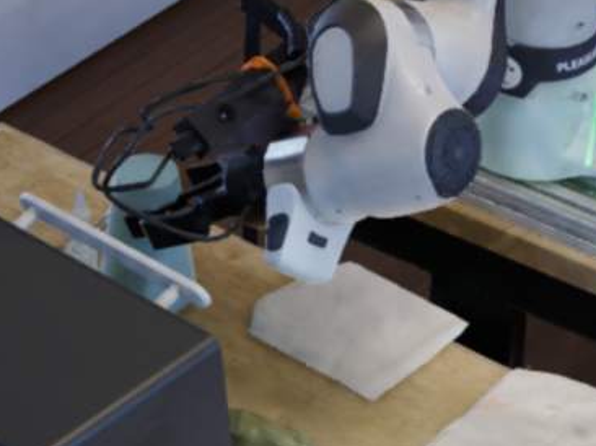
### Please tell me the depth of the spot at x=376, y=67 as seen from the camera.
Maybe 7.7 feet.

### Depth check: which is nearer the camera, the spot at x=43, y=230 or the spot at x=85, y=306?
The spot at x=85, y=306 sits closer.

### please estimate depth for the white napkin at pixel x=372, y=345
8.5 feet, roughly.

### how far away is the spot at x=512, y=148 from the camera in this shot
Depth: 9.2 feet.

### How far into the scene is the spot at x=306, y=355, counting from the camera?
That's 8.4 feet.

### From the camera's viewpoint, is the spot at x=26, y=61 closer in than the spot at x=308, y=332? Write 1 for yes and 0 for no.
0

